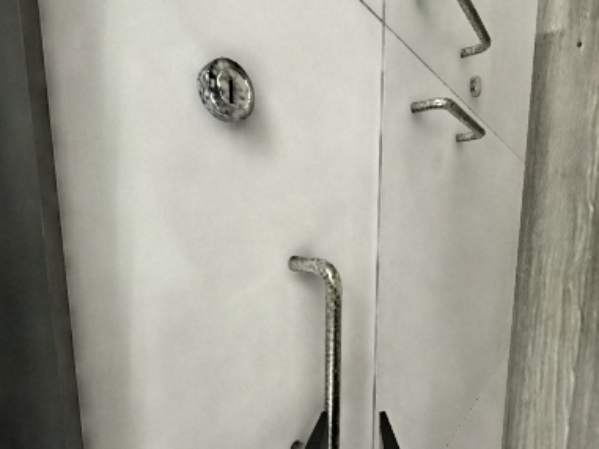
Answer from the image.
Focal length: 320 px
Query: The spot at pixel (318, 7) vs the spot at pixel (91, 284): how much deeper into the scene is the first?
Result: by 0.067 m
Query: The spot at pixel (569, 313) — depth?
Result: Approximately 0.588 m.
Query: I want to know how far the spot at pixel (104, 311) is from the camera.
Result: 0.111 m, roughly.
Query: How far is the spot at pixel (60, 214) from where the picture was taken?
Result: It's roughly 0.106 m from the lens.
Query: How much distance separates the camera from the spot at pixel (390, 262)?
Result: That's 0.230 m.
